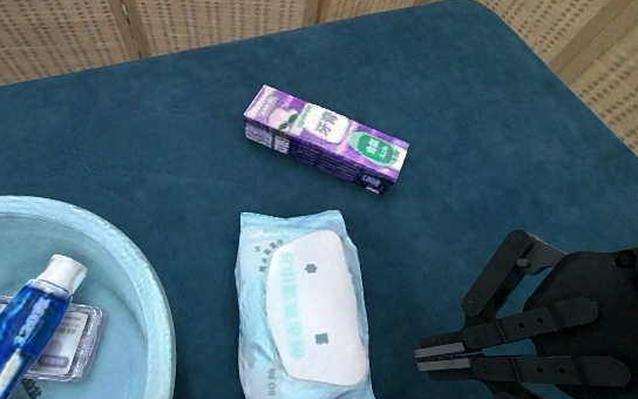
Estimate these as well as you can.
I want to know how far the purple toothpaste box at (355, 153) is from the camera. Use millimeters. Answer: 362 mm
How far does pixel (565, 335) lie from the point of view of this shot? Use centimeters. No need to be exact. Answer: 17 cm
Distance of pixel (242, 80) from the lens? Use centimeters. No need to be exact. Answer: 44 cm
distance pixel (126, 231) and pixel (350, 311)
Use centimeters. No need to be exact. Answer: 24 cm
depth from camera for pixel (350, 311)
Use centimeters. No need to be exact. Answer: 26 cm
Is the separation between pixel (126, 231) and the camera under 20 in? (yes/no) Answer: yes
